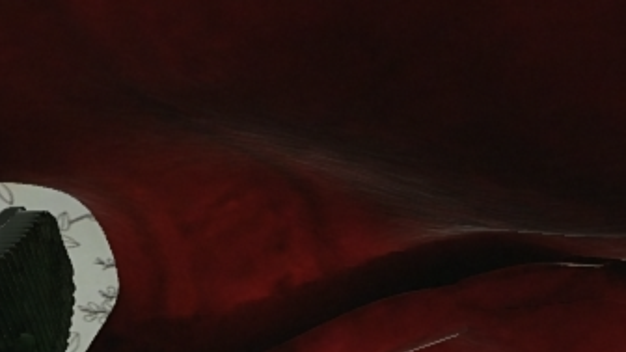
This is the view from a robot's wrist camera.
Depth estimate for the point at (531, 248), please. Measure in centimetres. ~10.1 cm
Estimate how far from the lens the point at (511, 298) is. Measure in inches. ~3.9 in
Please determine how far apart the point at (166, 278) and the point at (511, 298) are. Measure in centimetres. ~4.1 cm
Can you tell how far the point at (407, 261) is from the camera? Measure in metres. ~0.106 m
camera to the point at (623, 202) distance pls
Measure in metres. ~0.067 m
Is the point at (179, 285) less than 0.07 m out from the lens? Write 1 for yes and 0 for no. 0
